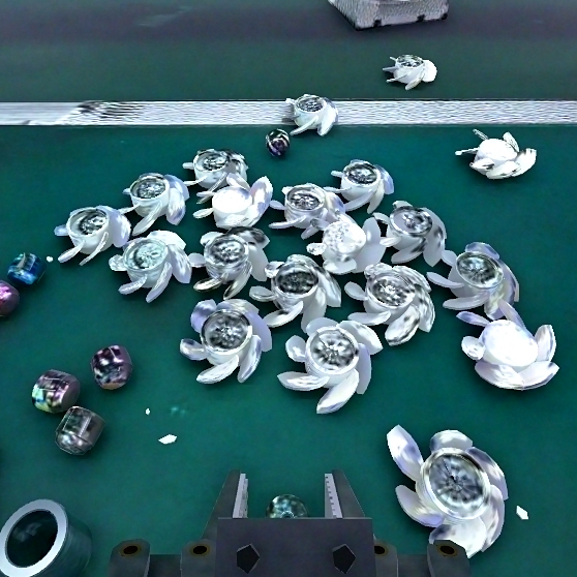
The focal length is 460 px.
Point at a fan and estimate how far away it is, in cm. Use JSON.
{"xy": [452, 493], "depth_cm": 19.4}
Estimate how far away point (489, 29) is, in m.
0.562
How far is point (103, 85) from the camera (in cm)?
47.2
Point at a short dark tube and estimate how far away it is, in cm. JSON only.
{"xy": [61, 571], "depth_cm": 17.2}
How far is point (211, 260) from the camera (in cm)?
28.4
